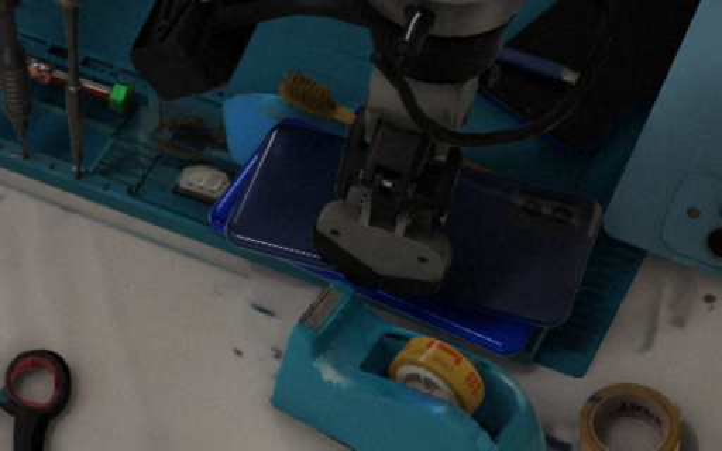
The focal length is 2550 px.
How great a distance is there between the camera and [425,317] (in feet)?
3.804

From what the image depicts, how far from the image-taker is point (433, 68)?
1.051m

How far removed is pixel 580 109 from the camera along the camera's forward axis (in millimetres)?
1251

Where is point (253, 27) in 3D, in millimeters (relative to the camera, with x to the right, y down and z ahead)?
(-46, -85, 1091)

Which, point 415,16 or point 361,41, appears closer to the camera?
point 415,16

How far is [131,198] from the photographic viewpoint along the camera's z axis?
121.7 centimetres

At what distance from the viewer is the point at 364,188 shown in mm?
1104

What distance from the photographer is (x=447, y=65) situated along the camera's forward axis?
1.050 m

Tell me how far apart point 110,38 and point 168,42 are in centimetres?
23.3

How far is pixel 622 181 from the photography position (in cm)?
122.4

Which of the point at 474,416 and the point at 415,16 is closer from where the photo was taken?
the point at 415,16

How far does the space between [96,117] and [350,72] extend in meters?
0.129

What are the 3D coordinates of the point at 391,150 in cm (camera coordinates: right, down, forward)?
(1.3, -3.2, 107.1)

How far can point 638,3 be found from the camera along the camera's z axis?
1295 millimetres

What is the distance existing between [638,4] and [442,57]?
0.275 metres

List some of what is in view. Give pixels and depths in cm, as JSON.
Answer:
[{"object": "wooden brush", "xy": [329, 107], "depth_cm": 124.0}, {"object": "blue tape dispenser", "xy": [349, 369], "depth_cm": 111.9}]

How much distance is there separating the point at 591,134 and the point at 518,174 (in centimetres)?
4.1

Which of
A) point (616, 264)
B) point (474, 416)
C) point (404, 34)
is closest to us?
point (404, 34)
